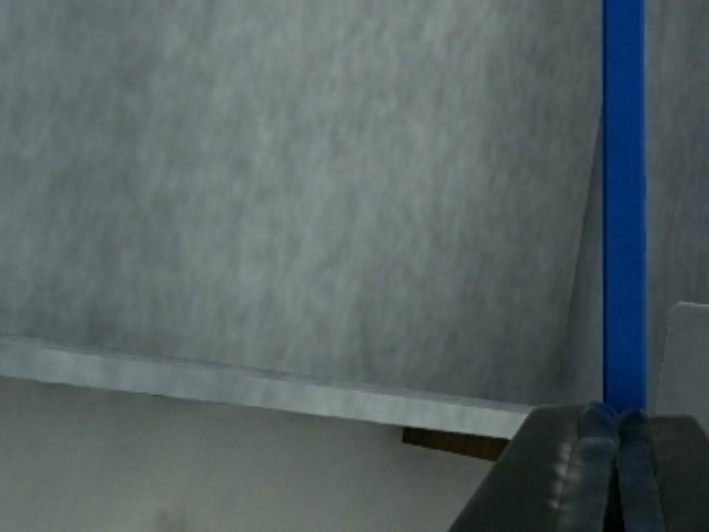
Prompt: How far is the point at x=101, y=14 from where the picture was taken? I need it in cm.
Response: 32.2 centimeters

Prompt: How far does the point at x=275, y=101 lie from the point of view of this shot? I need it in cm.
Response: 34.4 centimeters

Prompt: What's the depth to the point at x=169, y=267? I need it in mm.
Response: 333 millimeters

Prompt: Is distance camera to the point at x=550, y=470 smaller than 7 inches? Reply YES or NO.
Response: YES

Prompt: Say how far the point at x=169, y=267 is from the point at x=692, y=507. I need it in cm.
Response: 21.9 centimeters

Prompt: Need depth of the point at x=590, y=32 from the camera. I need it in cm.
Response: 38.8 centimeters

